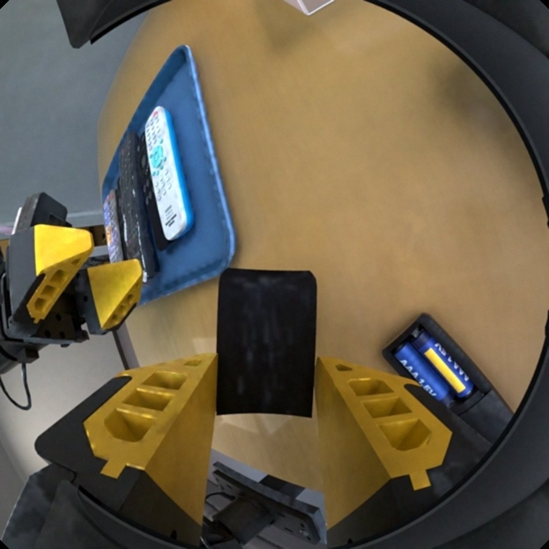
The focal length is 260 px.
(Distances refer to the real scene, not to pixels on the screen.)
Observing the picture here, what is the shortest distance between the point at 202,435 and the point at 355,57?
197 millimetres

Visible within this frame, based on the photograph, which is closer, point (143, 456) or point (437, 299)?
point (143, 456)

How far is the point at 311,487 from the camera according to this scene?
0.677ft

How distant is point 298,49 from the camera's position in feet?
0.44

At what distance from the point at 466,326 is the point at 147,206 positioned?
0.32m

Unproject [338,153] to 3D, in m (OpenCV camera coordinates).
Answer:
(0.037, -0.070, 0.138)

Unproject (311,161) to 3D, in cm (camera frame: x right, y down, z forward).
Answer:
(2.3, -7.0, 15.0)

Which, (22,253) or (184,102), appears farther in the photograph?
(184,102)

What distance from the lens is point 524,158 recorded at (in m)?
0.07

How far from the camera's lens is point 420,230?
0.383 ft

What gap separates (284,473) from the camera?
0.753 feet

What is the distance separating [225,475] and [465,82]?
503 millimetres

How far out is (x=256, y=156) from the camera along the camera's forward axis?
17.9cm

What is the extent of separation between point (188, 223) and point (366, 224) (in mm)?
156

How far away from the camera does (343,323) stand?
0.514ft

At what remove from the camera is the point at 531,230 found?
78 mm

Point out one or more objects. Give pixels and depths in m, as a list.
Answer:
- white remote (173, 210): 0.225 m
- blue battery (418, 363): 0.116 m
- black battery cover (271, 354): 0.097 m

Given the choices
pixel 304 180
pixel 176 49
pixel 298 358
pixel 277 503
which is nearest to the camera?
pixel 298 358
